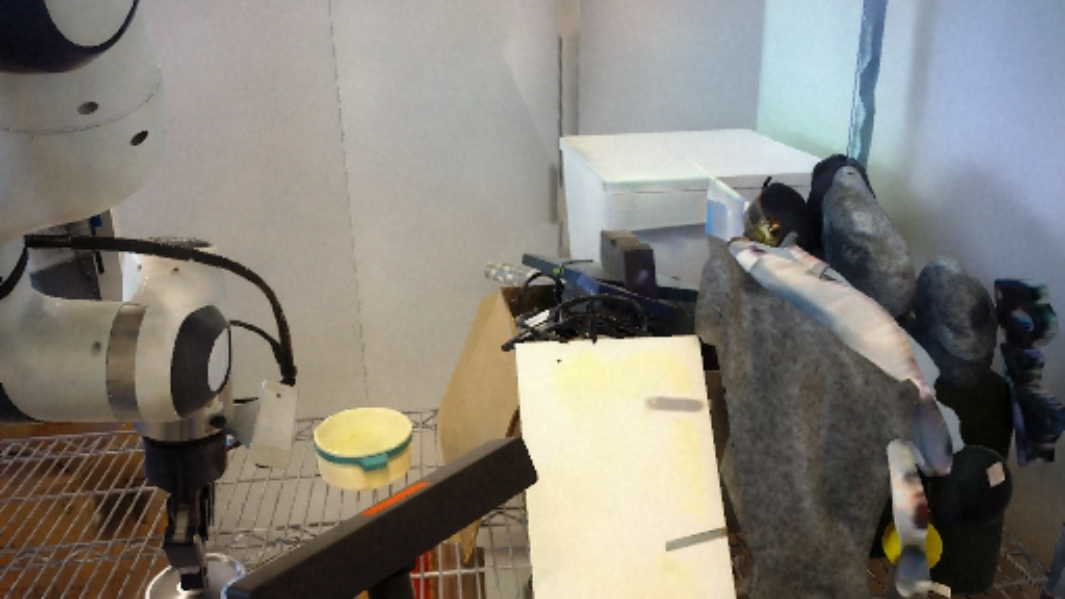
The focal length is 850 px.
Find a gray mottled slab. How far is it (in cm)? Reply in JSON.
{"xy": [837, 483], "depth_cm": 82.7}
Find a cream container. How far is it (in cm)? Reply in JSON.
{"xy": [371, 462], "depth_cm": 103.9}
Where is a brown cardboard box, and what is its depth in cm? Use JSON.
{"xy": [466, 417], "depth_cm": 111.3}
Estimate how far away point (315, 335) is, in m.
1.877
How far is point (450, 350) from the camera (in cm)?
191.4
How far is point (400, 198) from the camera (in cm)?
178.5
